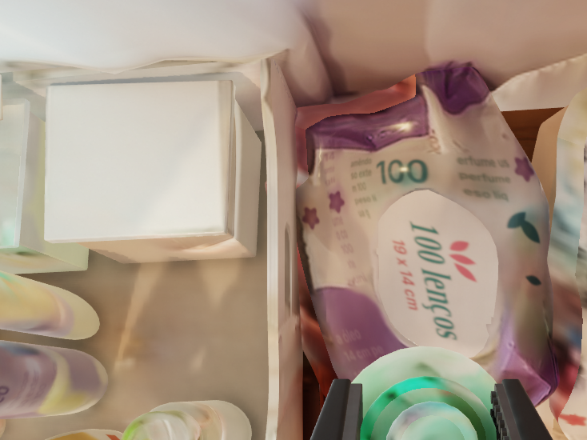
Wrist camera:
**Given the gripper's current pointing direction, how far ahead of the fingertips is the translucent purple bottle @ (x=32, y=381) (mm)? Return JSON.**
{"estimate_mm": 156}

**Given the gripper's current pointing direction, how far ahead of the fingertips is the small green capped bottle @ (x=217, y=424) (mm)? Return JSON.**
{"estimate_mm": 163}

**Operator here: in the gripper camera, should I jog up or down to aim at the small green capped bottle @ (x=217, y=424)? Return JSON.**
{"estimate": "down"}

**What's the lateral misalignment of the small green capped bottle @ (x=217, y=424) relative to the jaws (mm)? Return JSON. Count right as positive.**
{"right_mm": -95}

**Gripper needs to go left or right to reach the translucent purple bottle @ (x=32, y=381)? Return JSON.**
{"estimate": "left"}

